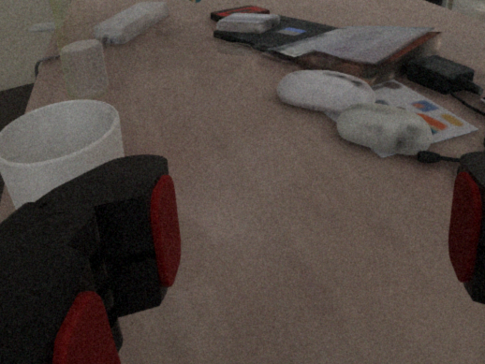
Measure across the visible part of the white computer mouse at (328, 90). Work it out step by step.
Actual size ≈ 11.9 cm
Edges: (279, 82), (375, 99)
Apparent size = √((375 − 279)² + (99 − 82)²) = 97 px
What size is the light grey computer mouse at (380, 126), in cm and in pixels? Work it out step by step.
Actual size ≈ 10.0 cm
Edges: (338, 116), (431, 139)
Apparent size = √((431 − 338)² + (139 − 116)²) = 96 px
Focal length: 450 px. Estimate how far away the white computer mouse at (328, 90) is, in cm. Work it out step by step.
Distance from the camera = focal length × actual size / apparent size = 450 × 11.9 / 97 = 55.2 cm
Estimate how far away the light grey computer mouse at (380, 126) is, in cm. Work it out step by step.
Distance from the camera = focal length × actual size / apparent size = 450 × 10.0 / 96 = 46.9 cm
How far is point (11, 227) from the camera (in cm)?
9.4
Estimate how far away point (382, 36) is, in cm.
68.6
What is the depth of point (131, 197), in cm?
12.0
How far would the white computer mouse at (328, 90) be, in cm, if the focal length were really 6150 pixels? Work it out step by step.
Distance from the camera = focal length × actual size / apparent size = 6150 × 11.9 / 97 = 754.5 cm
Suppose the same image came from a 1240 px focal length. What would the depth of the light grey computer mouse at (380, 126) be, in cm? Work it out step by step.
Distance from the camera = focal length × actual size / apparent size = 1240 × 10.0 / 96 = 129.2 cm
